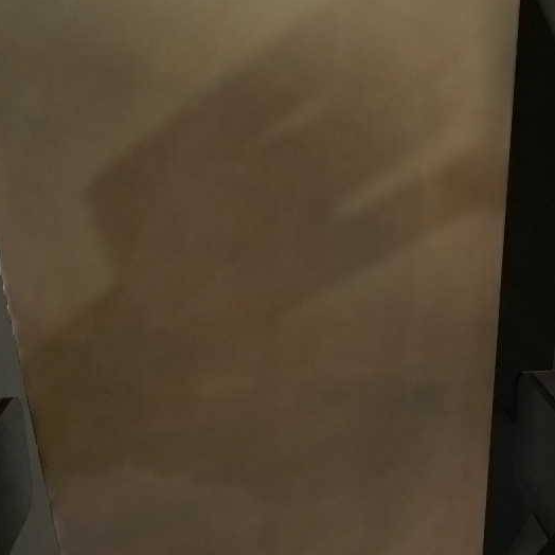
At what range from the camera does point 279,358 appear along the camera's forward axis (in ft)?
0.479

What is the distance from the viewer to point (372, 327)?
0.147 metres

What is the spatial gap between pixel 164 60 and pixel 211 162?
0.055 feet

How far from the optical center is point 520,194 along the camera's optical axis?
1.146 ft

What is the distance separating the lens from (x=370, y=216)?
0.138 m

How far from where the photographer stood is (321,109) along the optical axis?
129 millimetres

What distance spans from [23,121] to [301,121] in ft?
0.134

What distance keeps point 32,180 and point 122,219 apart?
0.57 inches

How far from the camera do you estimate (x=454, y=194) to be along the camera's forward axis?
0.139 metres

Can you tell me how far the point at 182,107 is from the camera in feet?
0.408

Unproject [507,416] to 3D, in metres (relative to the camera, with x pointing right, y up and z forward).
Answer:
(0.107, -0.065, 0.394)

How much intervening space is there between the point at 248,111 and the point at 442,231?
0.039 metres

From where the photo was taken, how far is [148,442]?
148 mm

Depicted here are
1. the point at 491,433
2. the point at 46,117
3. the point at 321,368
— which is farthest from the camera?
the point at 491,433

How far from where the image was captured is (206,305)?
139 mm

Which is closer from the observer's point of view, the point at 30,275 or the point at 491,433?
the point at 30,275

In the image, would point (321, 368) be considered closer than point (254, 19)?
No

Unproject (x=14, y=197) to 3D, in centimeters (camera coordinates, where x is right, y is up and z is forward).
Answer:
(-3.9, 1.2, 12.5)

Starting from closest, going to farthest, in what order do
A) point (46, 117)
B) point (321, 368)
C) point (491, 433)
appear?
1. point (46, 117)
2. point (321, 368)
3. point (491, 433)

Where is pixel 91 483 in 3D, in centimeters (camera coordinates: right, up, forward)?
(-3.3, -3.6, 14.9)

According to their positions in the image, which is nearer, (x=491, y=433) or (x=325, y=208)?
(x=325, y=208)

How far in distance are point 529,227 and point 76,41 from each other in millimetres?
263

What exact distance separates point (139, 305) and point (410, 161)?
1.95 inches
